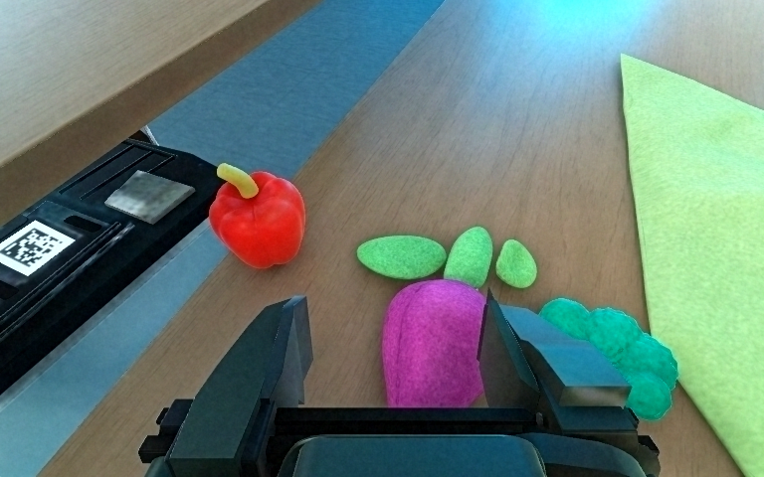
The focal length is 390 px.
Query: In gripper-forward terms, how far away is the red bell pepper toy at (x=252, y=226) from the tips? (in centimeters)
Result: Around 7.3 cm forward.
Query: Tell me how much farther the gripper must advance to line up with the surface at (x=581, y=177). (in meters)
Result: Roughly 0.167 m.
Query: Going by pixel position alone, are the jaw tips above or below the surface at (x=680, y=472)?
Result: In the image, the jaw tips are above the surface at (x=680, y=472).
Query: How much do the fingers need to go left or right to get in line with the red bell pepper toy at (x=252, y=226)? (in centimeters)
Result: That's 6.4 cm to the left.
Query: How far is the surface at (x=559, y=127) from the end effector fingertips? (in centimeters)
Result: roughly 25.7 cm
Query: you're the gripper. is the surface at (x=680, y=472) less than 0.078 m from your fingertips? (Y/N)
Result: N
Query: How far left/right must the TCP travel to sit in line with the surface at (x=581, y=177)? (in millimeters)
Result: About 134 mm to the right.
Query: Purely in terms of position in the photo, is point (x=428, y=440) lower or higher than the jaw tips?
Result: Point (x=428, y=440) is lower in the photo.
